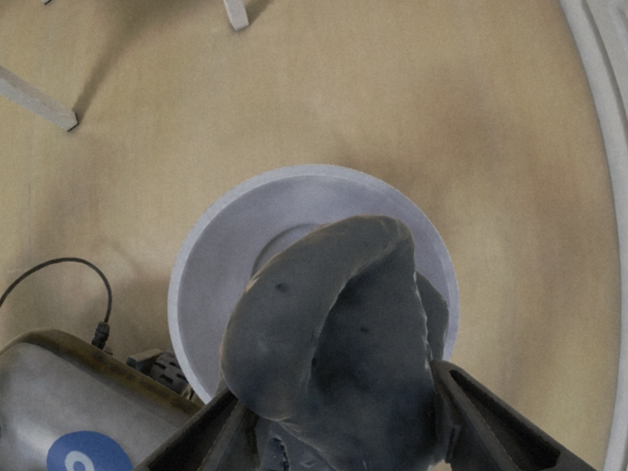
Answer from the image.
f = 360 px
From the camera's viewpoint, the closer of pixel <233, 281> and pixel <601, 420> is pixel <233, 281>.
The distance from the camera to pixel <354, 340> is seven centimetres.
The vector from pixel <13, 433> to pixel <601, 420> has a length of ninety-one centimetres.
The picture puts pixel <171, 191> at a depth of fifty-one centimetres.
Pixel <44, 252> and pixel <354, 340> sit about sixty-four centimetres from each other.
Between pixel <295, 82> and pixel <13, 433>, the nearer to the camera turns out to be pixel <13, 433>.
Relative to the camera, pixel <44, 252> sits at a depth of fifty-one centimetres.
